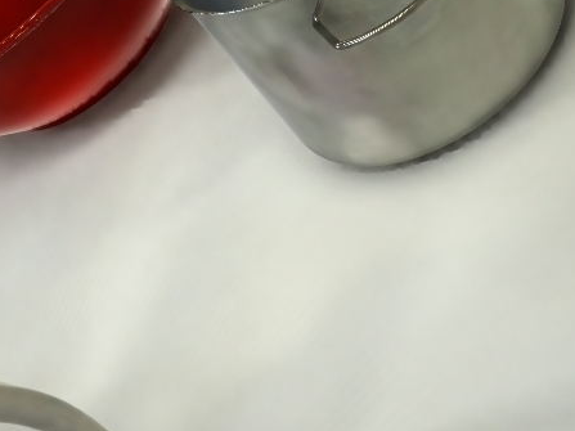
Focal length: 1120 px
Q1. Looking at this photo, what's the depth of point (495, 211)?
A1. 27.9 cm

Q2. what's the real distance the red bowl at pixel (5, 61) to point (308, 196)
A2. 12.6 cm

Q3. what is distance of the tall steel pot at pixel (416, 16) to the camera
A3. 27.2 cm

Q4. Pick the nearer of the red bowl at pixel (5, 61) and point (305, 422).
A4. point (305, 422)

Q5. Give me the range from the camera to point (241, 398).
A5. 29.0 cm

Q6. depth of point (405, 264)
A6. 28.6 cm

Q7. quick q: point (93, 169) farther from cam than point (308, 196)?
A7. yes

